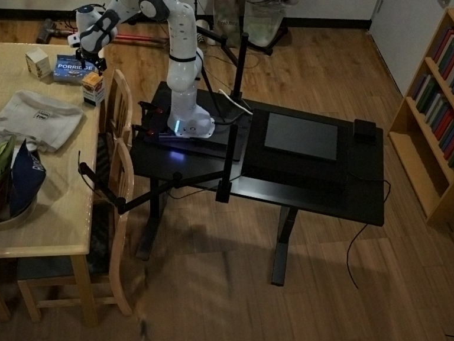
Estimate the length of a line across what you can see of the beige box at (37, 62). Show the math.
Real size ≈ 15.0 cm
Opposite edges: (34, 48), (41, 78)
Size in pixels = √((41 - 34)² + (78 - 48)²) = 31 px
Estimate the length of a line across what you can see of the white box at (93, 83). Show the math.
Real size ≈ 17.5 cm
Opposite edges: (93, 71), (93, 107)
Size in pixels = 107 - 71 = 36 px
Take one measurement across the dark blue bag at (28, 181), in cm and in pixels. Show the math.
Real size ≈ 11.6 cm
Opposite edges: (11, 176), (41, 186)
Size in pixels = √((41 - 11)² + (186 - 176)²) = 32 px
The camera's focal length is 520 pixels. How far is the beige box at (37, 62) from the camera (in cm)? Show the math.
Depth = focal length · real size / size in pixels = 520 · 15.0 / 31 = 251.6 cm
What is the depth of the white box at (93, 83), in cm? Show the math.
Depth = focal length · real size / size in pixels = 520 · 17.5 / 36 = 252.8 cm
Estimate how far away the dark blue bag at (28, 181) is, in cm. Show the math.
Depth = focal length · real size / size in pixels = 520 · 11.6 / 32 = 188.5 cm
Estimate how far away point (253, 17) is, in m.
4.022
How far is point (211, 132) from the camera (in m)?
2.470
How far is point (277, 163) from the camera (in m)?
2.354
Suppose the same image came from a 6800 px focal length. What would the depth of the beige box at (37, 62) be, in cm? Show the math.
Depth = focal length · real size / size in pixels = 6800 · 15.0 / 31 = 3290.3 cm
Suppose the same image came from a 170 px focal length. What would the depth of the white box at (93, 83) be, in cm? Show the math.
Depth = focal length · real size / size in pixels = 170 · 17.5 / 36 = 82.6 cm
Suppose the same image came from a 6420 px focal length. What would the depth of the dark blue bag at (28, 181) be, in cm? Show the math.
Depth = focal length · real size / size in pixels = 6420 · 11.6 / 32 = 2327.2 cm
